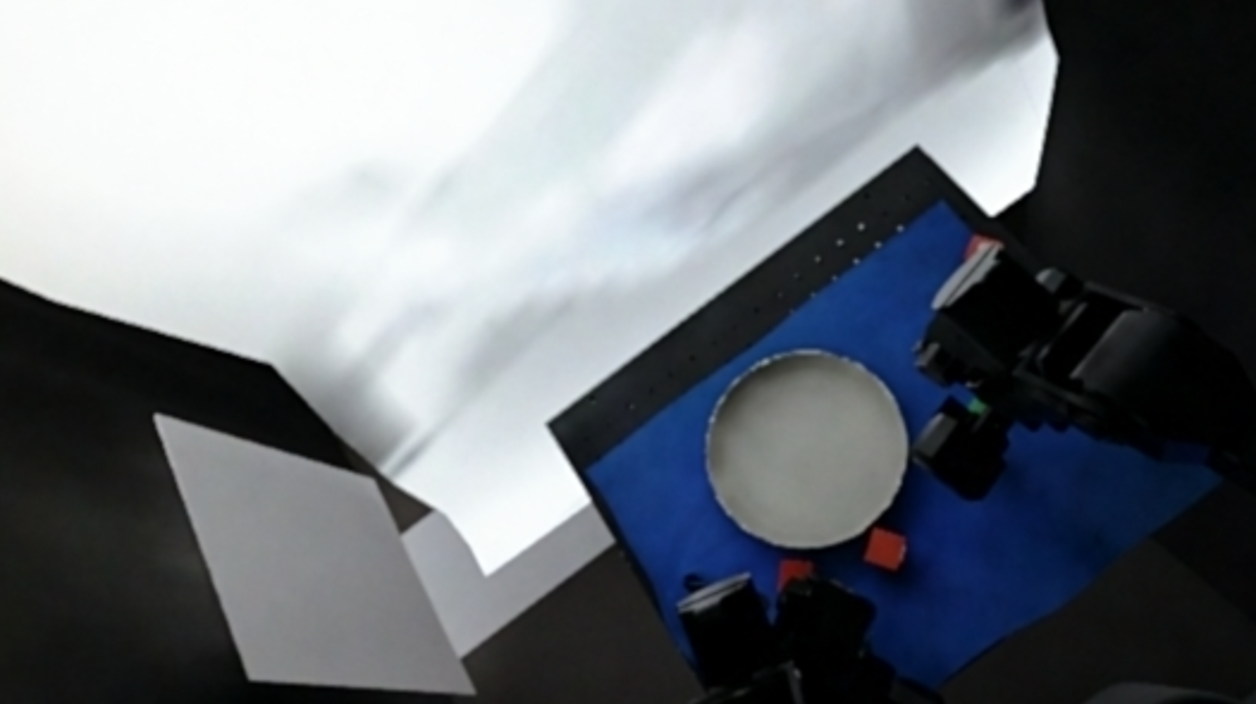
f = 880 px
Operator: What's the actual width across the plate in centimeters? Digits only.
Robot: 19.9
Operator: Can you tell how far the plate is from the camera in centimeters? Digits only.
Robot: 88.4
